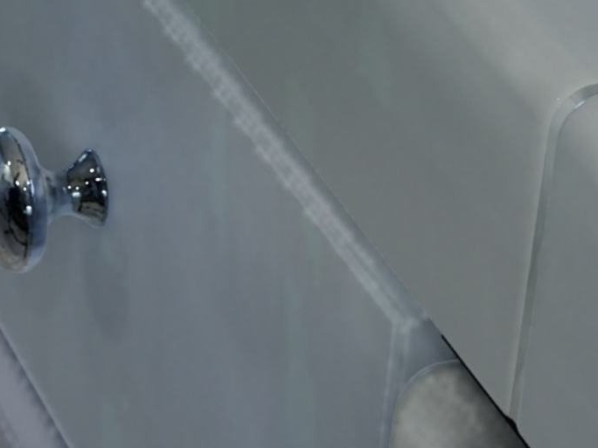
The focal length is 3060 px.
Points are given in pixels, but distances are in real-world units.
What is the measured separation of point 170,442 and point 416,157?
0.171 meters

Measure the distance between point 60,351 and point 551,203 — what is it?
0.277 meters

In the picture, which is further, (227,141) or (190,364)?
(190,364)

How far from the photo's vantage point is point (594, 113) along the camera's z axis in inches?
16.63

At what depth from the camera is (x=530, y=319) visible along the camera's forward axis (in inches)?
17.46

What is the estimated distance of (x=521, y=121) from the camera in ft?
1.432

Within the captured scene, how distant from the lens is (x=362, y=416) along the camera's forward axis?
53.0cm

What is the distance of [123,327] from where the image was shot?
0.647 metres

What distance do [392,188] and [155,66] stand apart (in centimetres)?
13.3

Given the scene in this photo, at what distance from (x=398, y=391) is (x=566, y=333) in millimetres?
88

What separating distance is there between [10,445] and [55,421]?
3.0 centimetres

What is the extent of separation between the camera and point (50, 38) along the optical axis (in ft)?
2.191

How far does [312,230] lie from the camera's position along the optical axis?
1.771 feet

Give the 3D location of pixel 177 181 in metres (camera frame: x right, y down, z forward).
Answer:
(-0.024, -0.008, 0.602)

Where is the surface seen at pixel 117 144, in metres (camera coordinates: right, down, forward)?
(-0.038, -0.017, 0.634)

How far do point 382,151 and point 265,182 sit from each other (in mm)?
76

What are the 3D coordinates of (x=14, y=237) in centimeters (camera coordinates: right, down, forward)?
(-5.9, 0.3, 63.4)

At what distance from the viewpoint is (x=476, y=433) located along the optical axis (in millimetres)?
465

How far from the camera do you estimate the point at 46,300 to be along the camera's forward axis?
697 millimetres
